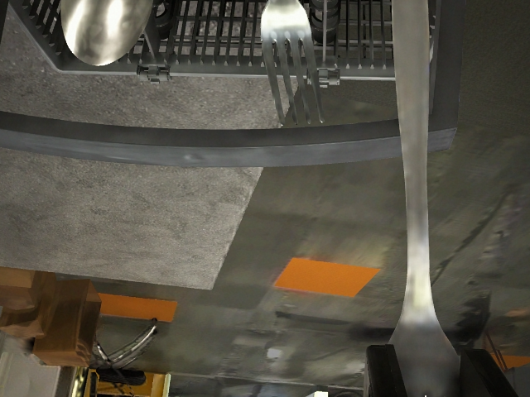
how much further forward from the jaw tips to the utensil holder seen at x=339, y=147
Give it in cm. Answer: 7.8 cm
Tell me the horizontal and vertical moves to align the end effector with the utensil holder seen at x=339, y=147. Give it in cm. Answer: Left 2.1 cm, up 5.9 cm
